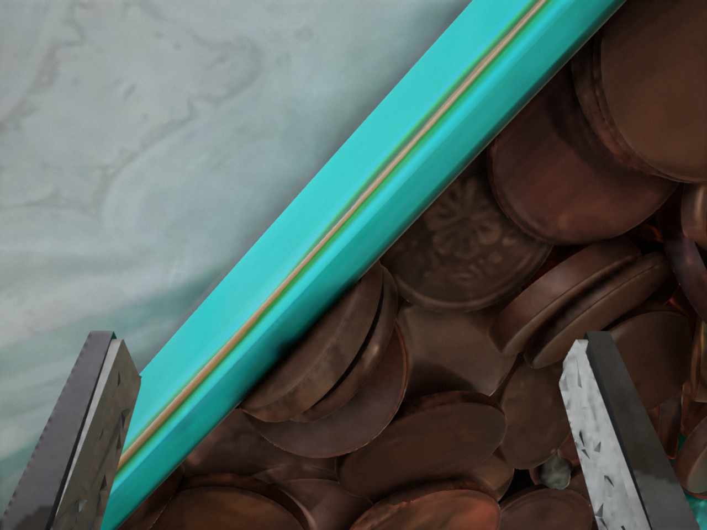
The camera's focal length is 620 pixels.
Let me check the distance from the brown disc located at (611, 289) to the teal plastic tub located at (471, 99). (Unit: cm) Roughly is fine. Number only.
11
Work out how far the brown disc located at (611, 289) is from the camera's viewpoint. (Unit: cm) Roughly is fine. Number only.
25
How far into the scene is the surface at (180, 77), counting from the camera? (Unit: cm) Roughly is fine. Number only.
26
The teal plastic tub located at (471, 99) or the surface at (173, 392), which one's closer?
teal plastic tub located at (471, 99)
